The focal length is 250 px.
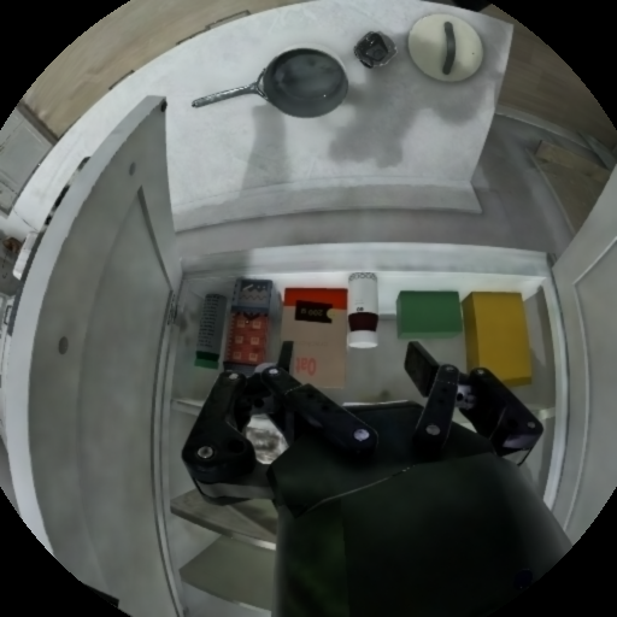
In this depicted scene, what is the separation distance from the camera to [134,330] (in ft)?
0.75

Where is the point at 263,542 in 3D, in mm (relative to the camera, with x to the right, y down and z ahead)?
(-78, 406, 281)

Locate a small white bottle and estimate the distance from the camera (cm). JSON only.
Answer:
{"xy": [369, 319], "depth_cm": 35.3}

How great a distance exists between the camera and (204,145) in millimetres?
666

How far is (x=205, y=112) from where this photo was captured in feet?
1.77

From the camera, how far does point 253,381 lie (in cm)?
11.4

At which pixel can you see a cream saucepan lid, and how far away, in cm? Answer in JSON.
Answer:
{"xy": [439, 65], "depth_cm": 33.1}

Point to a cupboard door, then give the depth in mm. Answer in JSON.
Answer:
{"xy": [124, 229], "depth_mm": 157}

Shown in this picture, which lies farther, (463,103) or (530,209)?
(530,209)

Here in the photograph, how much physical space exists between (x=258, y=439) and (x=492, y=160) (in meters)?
1.33

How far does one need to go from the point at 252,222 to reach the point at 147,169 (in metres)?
0.73

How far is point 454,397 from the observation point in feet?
0.28

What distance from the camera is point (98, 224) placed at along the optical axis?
10.6 cm

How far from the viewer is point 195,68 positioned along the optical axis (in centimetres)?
38.4

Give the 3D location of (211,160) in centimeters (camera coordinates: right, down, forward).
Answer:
(-35.6, -54.2, 73.9)

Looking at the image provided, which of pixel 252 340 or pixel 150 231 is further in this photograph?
pixel 252 340

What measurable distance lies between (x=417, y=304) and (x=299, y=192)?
2.070 feet

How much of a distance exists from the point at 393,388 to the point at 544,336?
0.39m

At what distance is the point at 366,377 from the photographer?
23.36 inches
